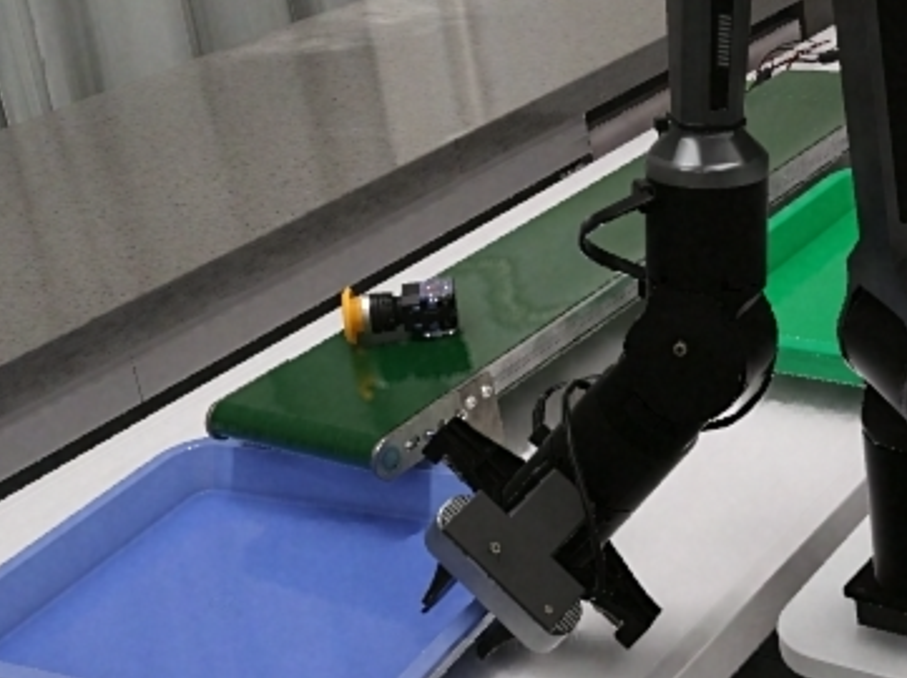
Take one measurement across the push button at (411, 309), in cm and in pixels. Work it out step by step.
True size ≈ 7.5 cm
Endpoints: (344, 316), (456, 305)
Apparent size = √((456 − 344)² + (316 − 305)²) = 113 px
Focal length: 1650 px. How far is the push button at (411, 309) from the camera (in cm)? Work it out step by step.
Depth = focal length × true size / apparent size = 1650 × 7.5 / 113 = 109.5 cm
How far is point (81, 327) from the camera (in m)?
1.160
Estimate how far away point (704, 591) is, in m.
0.900
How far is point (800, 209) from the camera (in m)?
1.296
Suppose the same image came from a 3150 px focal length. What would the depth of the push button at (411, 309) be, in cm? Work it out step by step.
Depth = focal length × true size / apparent size = 3150 × 7.5 / 113 = 209.1 cm
